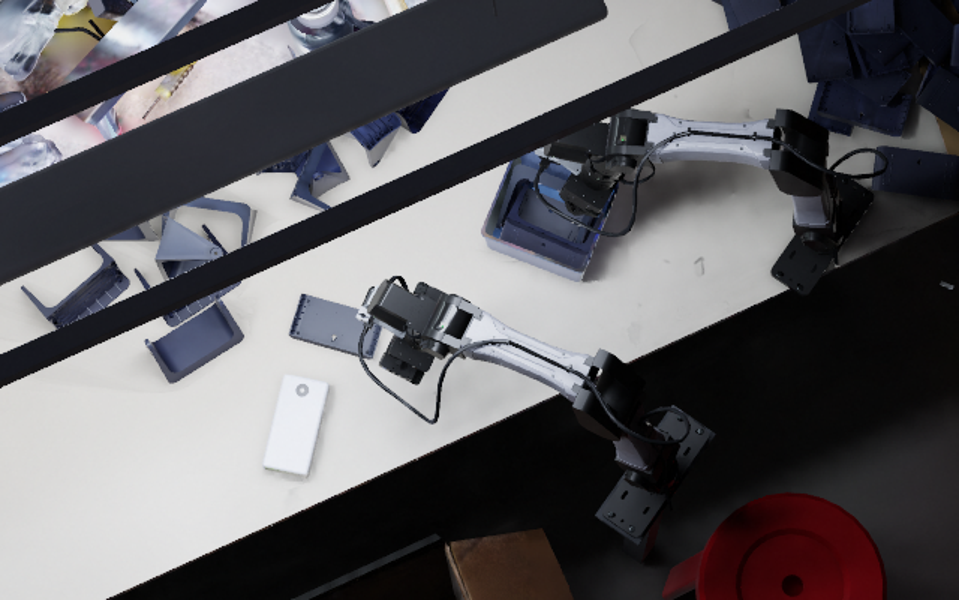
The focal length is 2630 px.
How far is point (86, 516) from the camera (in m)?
4.03
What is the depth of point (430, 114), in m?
4.17
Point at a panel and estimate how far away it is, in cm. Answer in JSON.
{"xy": [940, 41], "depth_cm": 413.3}
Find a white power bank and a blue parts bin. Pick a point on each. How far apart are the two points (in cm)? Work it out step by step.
White power bank: pixel (303, 437), depth ≈ 401.9 cm
Blue parts bin: pixel (534, 161), depth ≈ 409.4 cm
Offset across the image ≈ 55.3 cm
Depth offset = 409.4 − 401.9 = 7.5 cm
Distance = √(offset across the image² + depth offset²) = √(55.3² + 7.5²) = 55.8 cm
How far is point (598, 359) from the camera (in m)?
3.60
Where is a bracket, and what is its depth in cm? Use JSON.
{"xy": [243, 212], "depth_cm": 407.0}
